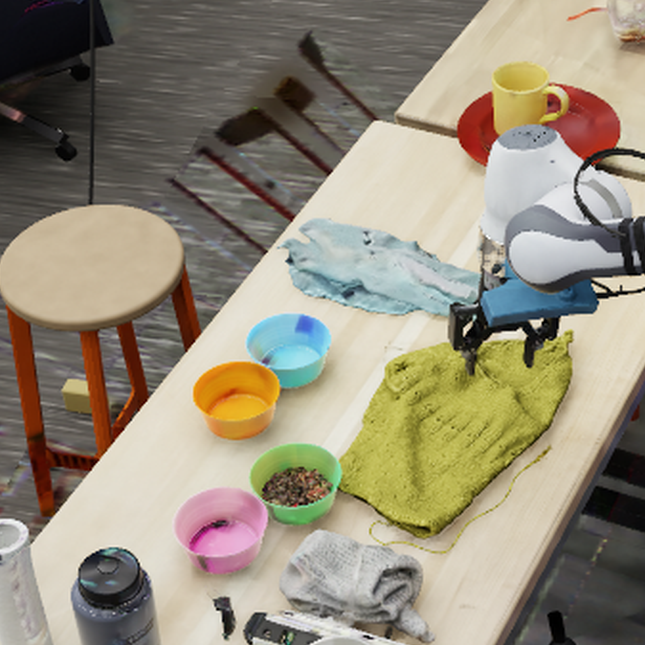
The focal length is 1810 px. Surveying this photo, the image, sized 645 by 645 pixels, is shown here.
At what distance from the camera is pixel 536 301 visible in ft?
7.074

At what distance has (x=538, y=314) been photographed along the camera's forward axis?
2.158m

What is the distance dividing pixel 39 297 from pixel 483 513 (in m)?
1.158

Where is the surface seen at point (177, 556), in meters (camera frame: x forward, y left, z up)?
(2.275, 0.183, -0.294)

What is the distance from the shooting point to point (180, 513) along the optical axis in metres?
2.269

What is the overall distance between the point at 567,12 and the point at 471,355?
1.113m

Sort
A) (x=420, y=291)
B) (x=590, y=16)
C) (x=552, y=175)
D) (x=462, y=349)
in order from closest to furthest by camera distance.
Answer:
(x=552, y=175) < (x=462, y=349) < (x=420, y=291) < (x=590, y=16)

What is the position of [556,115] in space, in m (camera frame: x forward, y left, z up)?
(2.869, -0.368, 0.326)

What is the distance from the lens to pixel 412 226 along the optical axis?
108.82 inches

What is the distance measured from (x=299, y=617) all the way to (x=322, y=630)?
1.29 inches

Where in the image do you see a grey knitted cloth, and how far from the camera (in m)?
[328,586], 2.159 m

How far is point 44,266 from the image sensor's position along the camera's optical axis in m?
3.235

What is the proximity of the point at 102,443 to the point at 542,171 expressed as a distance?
4.627ft

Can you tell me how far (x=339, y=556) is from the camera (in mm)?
2186

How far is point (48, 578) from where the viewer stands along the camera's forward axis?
2259mm

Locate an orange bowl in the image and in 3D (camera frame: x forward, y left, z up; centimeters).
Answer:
(230, 406), at (247.6, 12.6, -11.5)

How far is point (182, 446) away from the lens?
7.959 feet

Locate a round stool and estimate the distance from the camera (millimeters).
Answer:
[119, 263], 3228 millimeters

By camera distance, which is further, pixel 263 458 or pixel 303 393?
pixel 303 393

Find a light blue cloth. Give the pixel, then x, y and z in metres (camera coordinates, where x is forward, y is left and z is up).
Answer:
(391, 268), at (2.666, -0.101, 0.079)

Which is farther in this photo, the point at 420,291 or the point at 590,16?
the point at 590,16
